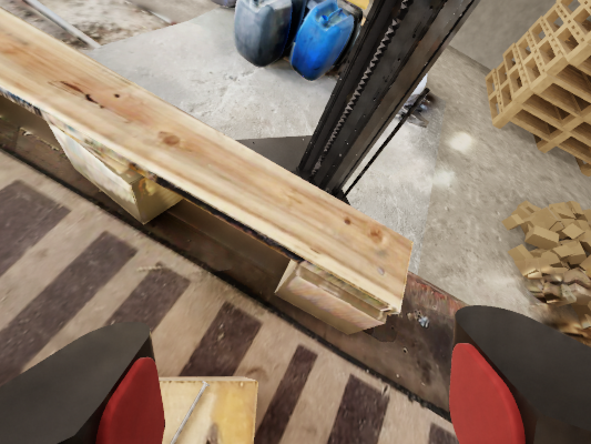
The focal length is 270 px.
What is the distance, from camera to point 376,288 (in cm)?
22.6

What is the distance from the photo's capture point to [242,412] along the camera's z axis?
169mm

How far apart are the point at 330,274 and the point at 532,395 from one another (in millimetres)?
163

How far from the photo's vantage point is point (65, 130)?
0.225 metres

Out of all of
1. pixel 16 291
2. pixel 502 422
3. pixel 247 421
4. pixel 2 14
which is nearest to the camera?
pixel 502 422

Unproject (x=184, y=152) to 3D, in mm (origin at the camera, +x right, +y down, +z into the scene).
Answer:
(-98, -61, 237)

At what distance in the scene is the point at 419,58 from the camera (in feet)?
1.550

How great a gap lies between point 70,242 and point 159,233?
0.244ft

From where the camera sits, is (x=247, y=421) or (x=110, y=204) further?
(x=110, y=204)

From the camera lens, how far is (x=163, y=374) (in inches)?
8.82

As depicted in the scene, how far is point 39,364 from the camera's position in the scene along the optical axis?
0.258 feet

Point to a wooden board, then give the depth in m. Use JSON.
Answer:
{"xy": [260, 209], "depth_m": 0.231}

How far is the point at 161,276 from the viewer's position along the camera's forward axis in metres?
0.259

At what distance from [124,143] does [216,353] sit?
0.198 meters

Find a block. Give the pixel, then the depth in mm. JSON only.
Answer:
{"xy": [121, 190], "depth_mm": 245}

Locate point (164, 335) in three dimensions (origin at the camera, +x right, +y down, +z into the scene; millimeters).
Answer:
(-116, 101, 237)

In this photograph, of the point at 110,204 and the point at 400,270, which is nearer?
the point at 400,270

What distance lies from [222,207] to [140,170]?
76 mm

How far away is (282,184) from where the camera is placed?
251mm
